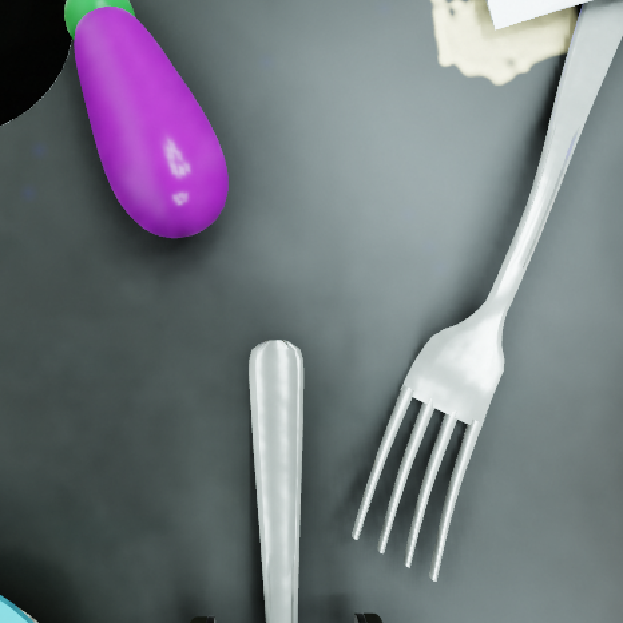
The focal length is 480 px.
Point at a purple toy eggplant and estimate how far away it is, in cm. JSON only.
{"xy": [162, 161], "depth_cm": 11.8}
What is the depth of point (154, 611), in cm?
13.3
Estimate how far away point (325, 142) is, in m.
0.154
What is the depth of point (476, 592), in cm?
13.3
